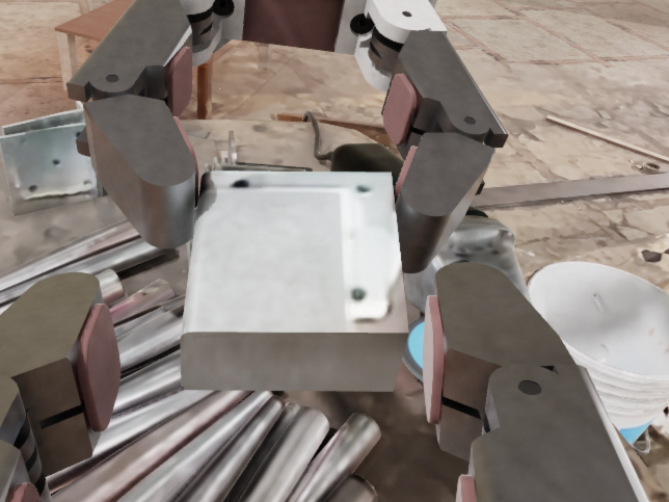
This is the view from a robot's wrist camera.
[request] Give me the range from the camera to the steel angle bracket at <281, 300>. (Unit: m)
[reply] 0.207
[request] How much distance separates the camera from the point at <515, 337>? (Unit: m)
[reply] 0.161
[request] Tell me the distance from the viewpoint to the point at <24, 283>. (Unit: m)
[reply] 0.438
[request] How far is the point at <176, 29> from where the picture was taken? (Unit: m)
[reply] 0.273
[request] Determine whether the point at <101, 493> is positioned farther from the camera than the point at <58, 115>. (Y/N)
[reply] N.
